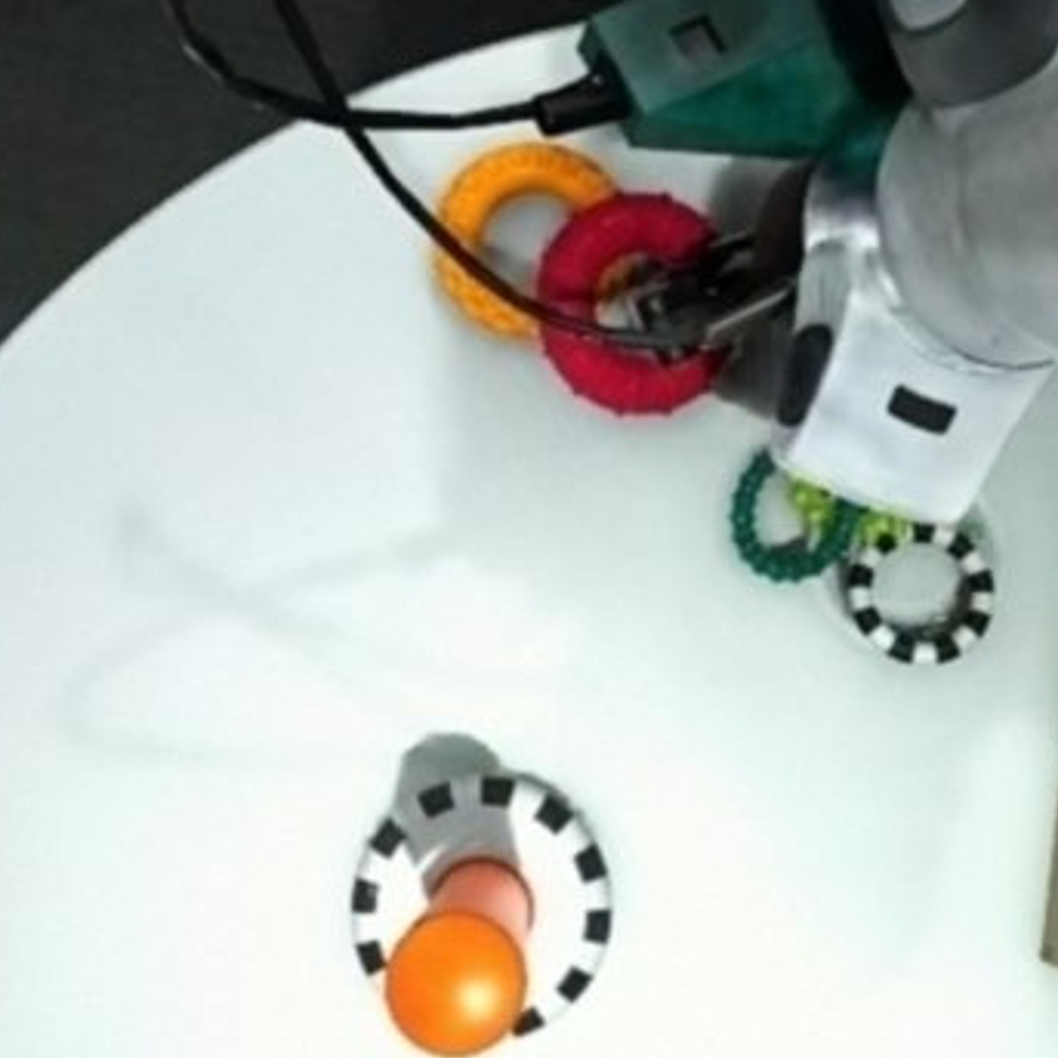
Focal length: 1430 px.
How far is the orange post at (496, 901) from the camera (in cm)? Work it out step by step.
Actual size: about 10.5 cm
Edge pixels: (364, 968), (601, 849)
Size in pixels = sqrt((601 - 364)^2 + (968 - 849)^2) = 265 px
Depth = focal length * actual size / size in pixels = 1430 * 10.5 / 265 = 56.7 cm
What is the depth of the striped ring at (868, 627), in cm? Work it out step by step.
Actual size: about 5.9 cm
Edge pixels: (849, 593), (992, 593)
Size in pixels = 992 - 849 = 143 px
Depth = focal length * actual size / size in pixels = 1430 * 5.9 / 143 = 59.0 cm
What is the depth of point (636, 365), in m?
0.598
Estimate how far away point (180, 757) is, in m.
0.602
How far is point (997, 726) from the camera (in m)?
0.615
